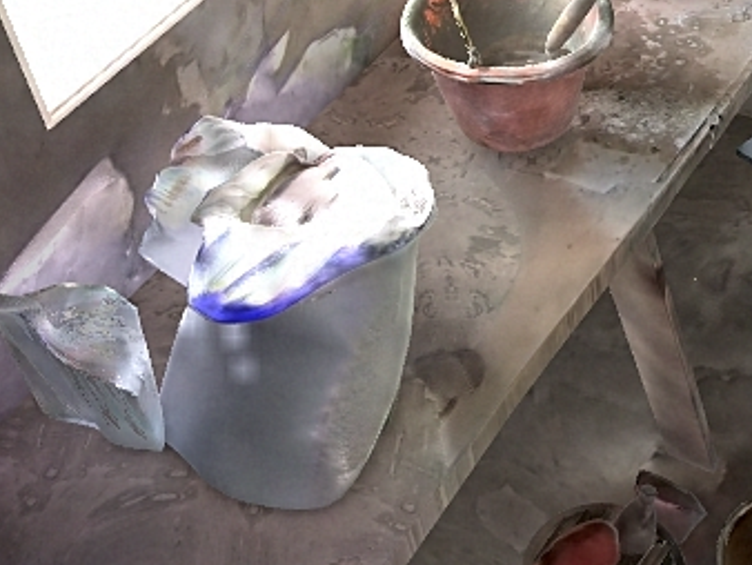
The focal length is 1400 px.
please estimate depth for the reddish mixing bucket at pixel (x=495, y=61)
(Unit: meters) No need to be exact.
2.2 m.
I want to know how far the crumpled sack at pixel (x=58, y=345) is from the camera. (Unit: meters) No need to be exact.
1.6 m.
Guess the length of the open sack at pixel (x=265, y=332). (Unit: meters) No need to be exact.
0.5 m.
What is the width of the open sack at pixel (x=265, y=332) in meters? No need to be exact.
0.3 m.
